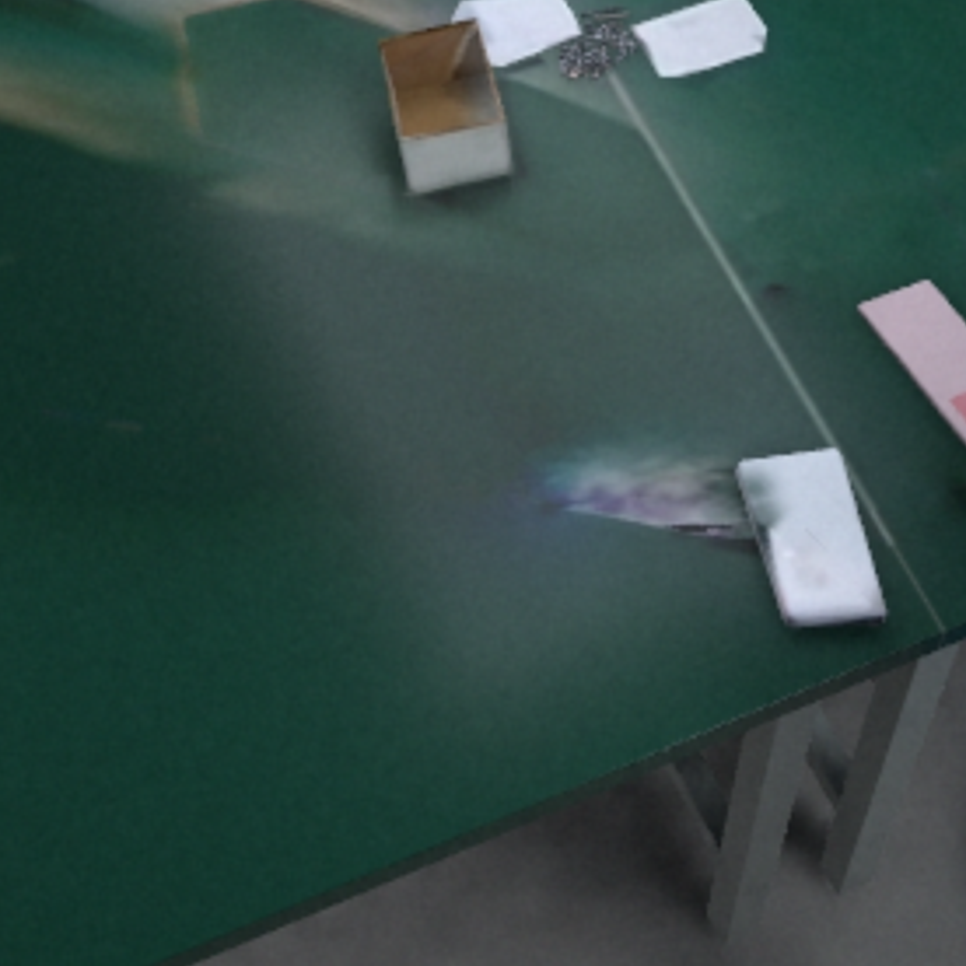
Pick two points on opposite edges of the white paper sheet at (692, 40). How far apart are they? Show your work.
Physical size ≈ 10.5 cm
Edge pixels: (647, 55), (759, 18)
Apparent size = √((759 − 647)² + (55 − 18)²) = 118 px
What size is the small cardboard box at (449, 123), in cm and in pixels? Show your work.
Physical size ≈ 13.4 cm
Edge pixels: (428, 28), (462, 181)
Apparent size = √((462 − 428)² + (181 − 28)²) = 157 px
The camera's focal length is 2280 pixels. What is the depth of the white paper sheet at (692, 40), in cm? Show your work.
Distance = focal length × physical size / apparent size = 2280 × 10.5 / 118 = 202.9 cm
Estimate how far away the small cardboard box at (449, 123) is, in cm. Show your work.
Distance = focal length × physical size / apparent size = 2280 × 13.4 / 157 = 194.6 cm
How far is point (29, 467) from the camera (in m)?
1.732
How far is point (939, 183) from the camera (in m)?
1.879
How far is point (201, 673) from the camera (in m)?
1.638
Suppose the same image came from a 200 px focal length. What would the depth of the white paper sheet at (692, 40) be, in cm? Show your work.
Distance = focal length × physical size / apparent size = 200 × 10.5 / 118 = 17.8 cm
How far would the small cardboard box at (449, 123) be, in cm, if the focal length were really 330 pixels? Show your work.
Distance = focal length × physical size / apparent size = 330 × 13.4 / 157 = 28.2 cm
